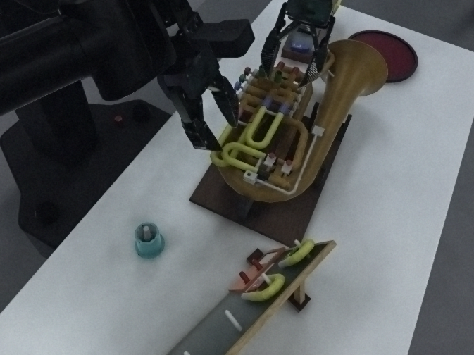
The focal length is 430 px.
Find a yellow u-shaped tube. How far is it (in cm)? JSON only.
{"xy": [255, 296], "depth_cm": 57.8}
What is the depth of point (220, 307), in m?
0.693
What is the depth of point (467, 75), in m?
1.109
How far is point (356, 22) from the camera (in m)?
1.227
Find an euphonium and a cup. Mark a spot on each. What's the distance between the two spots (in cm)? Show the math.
Euphonium: pixel (356, 61), depth ≈ 92.5 cm
Cup: pixel (157, 248), depth ≈ 77.5 cm
Offset in the image plane ≈ 53.9 cm
Depth offset = 92.5 - 77.5 = 15.0 cm
Total distance = √(offset in the image plane² + depth offset²) = √(53.9² + 15.0²) = 55.9 cm
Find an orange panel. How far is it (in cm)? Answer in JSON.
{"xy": [265, 260], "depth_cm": 74.1}
